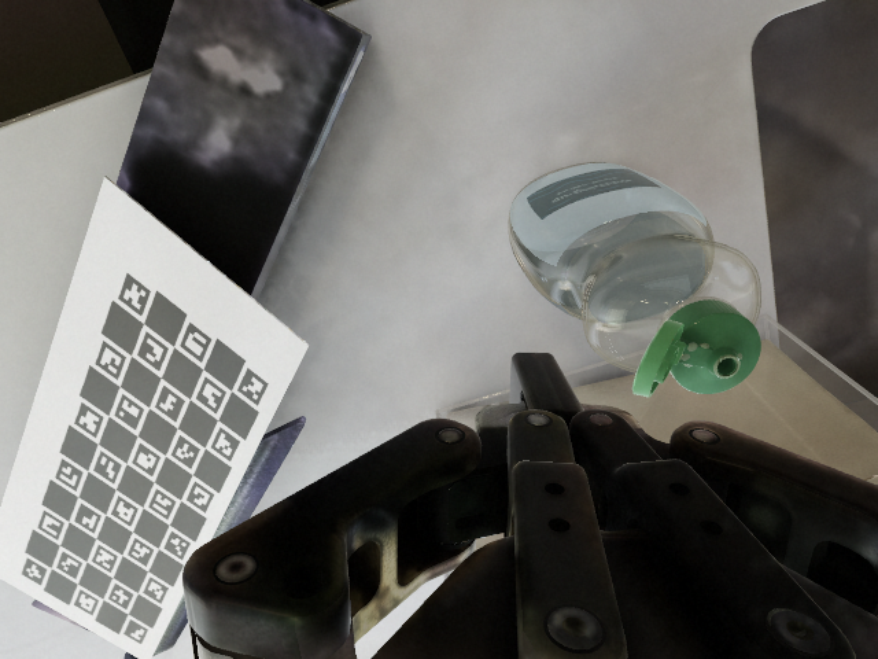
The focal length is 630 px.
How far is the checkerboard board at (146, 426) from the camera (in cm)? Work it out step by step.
Real size ~ 14.2 cm
Edges: (37, 392), (279, 469)
Size in pixels = sqrt((279 - 37)**2 + (469 - 392)**2) = 254 px
Depth = focal length * real size / size in pixels = 630 * 14.2 / 254 = 35.2 cm
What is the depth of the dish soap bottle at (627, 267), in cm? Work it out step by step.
Real size ~ 7.3 cm
Edges: (577, 318), (692, 203)
Size in pixels = sqrt((692 - 577)**2 + (318 - 203)**2) = 163 px
Depth = focal length * real size / size in pixels = 630 * 7.3 / 163 = 28.2 cm
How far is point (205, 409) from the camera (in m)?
0.36
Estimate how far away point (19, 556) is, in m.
0.41
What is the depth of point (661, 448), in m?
0.13
